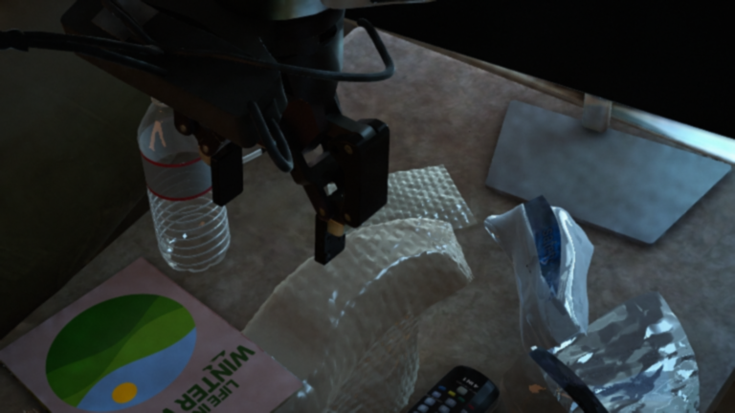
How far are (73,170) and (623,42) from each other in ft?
1.588

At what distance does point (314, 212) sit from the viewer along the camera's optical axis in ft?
3.998

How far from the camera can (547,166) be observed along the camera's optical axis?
4.082 feet

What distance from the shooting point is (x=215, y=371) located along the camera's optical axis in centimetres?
104.7

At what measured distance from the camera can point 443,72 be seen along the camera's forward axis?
1.366m

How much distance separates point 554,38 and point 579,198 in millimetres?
157

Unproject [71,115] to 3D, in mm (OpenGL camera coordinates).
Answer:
(-259, 80, -1147)

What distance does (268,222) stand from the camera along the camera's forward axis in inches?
47.70

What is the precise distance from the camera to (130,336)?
1.094m

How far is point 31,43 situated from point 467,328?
61.5cm

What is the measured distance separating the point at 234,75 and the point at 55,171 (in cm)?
55.3

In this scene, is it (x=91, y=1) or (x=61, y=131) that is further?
(x=61, y=131)

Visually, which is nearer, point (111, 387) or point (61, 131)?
point (111, 387)

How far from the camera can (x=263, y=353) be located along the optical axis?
41.41 inches

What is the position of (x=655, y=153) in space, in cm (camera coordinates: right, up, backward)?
(27.5, 5.1, -125.3)

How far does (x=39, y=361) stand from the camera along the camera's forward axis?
1088 millimetres

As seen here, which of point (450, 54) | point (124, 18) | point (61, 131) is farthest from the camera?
point (450, 54)

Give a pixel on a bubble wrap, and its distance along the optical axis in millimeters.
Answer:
(397, 358), 1022 millimeters
